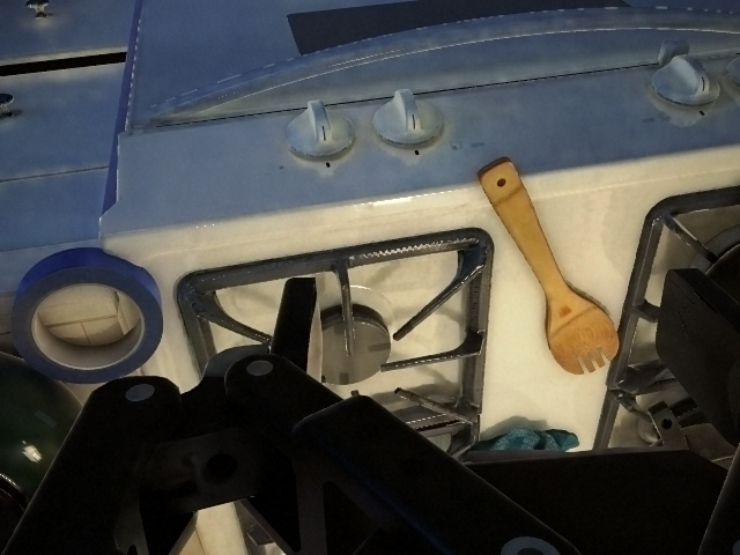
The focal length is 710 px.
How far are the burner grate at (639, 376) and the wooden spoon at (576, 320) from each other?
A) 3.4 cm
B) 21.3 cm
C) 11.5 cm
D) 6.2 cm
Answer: C
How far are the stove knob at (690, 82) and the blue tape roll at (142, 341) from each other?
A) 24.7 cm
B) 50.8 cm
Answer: B
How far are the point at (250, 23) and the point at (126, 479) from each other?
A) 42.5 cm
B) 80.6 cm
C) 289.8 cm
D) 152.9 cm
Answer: B
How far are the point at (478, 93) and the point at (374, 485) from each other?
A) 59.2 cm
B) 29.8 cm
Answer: A
